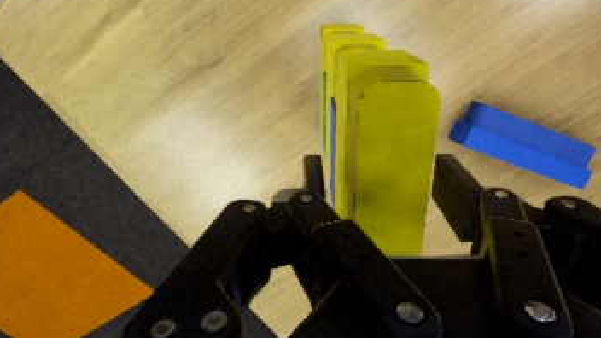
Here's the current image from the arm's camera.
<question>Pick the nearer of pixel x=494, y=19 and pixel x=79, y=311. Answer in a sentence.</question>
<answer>Measured from the camera, the closer of pixel x=494, y=19 and pixel x=79, y=311 is pixel x=494, y=19.</answer>
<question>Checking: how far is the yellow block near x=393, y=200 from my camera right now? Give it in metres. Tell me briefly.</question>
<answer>The depth at the yellow block near x=393, y=200 is 0.141 metres.</answer>
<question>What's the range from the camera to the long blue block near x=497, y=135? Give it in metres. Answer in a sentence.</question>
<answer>Looking through the camera, the long blue block near x=497, y=135 is about 0.320 metres away.</answer>
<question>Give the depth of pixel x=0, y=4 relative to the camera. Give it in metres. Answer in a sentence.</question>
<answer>In this image, the depth of pixel x=0, y=4 is roughly 0.303 metres.</answer>
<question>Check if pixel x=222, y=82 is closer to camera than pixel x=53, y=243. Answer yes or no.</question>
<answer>yes</answer>
